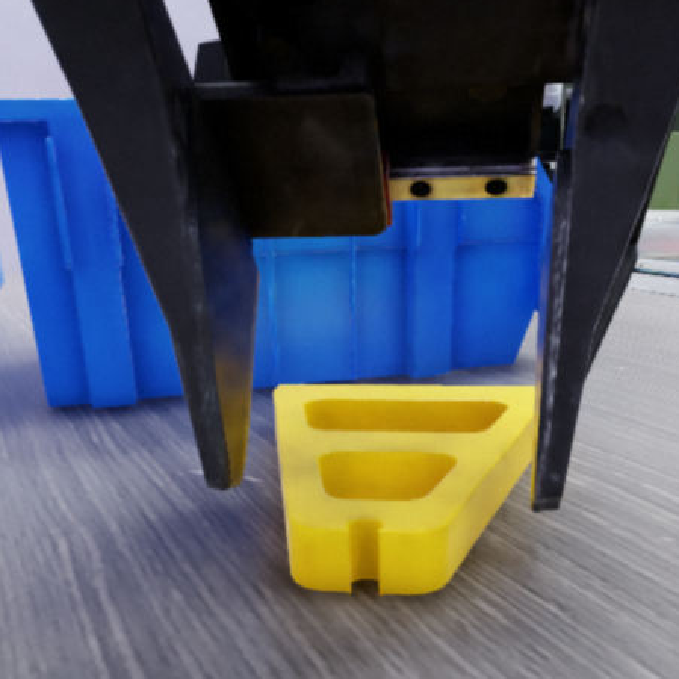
Tell me the distance from the viewpoint to the yellow wedge shaped block seen at (x=345, y=477). Report lengths in metres. Number only.
Answer: 0.219
Tell me the distance from the viewpoint to the surface at (x=241, y=421). Report lengths in metres. Number only.
Answer: 0.205
Tell me the distance from the viewpoint to the surface at (x=217, y=133). Report lengths in metres. Number only.
Answer: 0.208
Tell me the distance from the viewpoint to the surface at (x=647, y=664). Report lengths in metres. Number only.
Answer: 0.140
Tell me the distance from the viewpoint to the surface at (x=319, y=275). Report lengths in metres. Number only.
Answer: 0.346
Tell me the distance from the viewpoint to the surface at (x=220, y=644). Report lengths in metres. Number only.
Answer: 0.151
